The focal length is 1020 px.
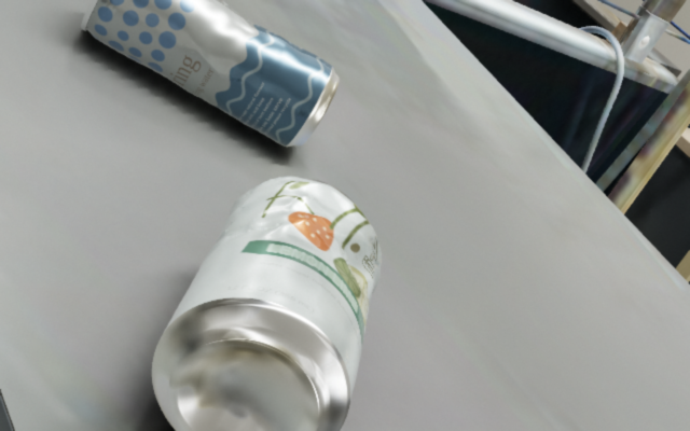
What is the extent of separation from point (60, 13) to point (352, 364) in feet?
1.019

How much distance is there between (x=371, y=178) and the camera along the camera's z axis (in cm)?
61.1

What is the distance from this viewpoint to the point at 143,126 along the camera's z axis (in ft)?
1.658

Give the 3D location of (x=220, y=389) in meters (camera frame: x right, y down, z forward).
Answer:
(-0.041, 0.057, 0.335)

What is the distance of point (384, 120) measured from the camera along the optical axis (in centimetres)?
70.1

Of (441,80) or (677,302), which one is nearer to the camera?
(677,302)

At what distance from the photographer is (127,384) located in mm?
355

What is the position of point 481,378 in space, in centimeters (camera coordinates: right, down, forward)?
(6.6, 7.9, 49.6)

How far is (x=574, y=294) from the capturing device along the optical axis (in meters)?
0.645

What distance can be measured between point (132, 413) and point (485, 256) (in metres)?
0.314

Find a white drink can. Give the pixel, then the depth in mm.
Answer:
(319, 260), 356 mm

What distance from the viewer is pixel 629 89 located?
1516mm

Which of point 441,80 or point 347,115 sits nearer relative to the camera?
point 347,115

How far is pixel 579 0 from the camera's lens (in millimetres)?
1666

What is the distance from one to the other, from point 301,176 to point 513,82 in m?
0.855

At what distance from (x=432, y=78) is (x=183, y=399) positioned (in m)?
0.555

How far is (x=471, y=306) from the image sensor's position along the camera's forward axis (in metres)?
0.551

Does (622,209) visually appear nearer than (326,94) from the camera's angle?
No
